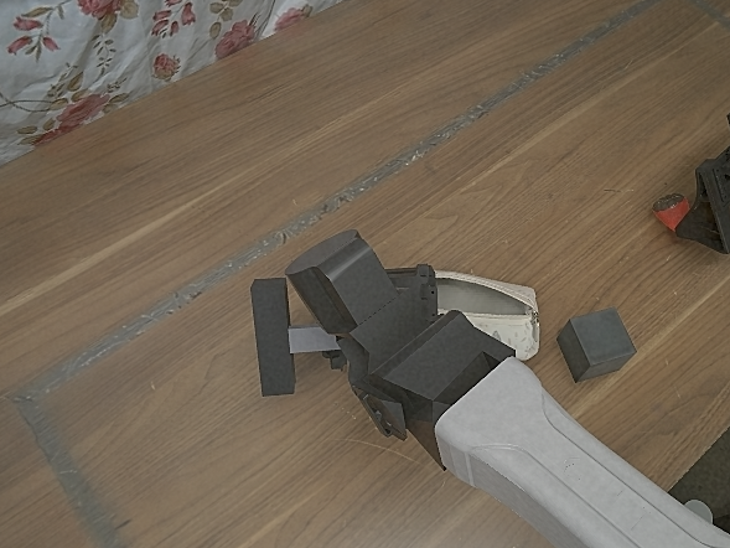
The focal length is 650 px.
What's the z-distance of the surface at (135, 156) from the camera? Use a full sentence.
The z-distance from the camera to the surface at (135, 156) is 79.9 cm.
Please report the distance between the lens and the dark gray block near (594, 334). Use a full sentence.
The range from the camera to the dark gray block near (594, 334) is 63.5 cm.
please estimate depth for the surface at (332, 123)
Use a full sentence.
The depth of the surface at (332, 123) is 82.9 cm.
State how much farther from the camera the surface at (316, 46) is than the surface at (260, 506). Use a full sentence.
The range offset of the surface at (316, 46) beyond the surface at (260, 506) is 28.4 cm.
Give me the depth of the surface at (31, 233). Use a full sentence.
Looking through the camera, the surface at (31, 233) is about 74.7 cm away.
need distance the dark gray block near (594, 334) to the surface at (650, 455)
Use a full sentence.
The distance from the dark gray block near (594, 334) to the surface at (650, 455) is 13.4 cm.
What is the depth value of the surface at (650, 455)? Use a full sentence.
Seen from the camera, the surface at (650, 455) lies at a depth of 62.8 cm.
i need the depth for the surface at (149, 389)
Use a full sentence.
The distance between the lens and the surface at (149, 389) is 66.2 cm.
